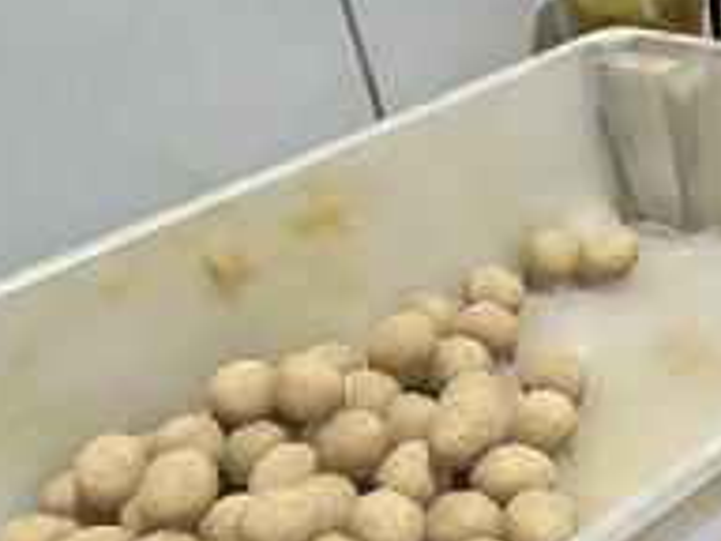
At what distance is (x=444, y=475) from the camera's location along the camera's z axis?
17.62 inches

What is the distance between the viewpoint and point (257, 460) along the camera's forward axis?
482 mm

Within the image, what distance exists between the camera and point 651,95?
0.585 m

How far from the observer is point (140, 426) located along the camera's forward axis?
1.705ft

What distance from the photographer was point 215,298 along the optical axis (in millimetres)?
530

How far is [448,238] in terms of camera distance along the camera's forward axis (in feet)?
1.915

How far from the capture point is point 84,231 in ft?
2.074

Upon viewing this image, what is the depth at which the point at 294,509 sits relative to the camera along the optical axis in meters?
0.415
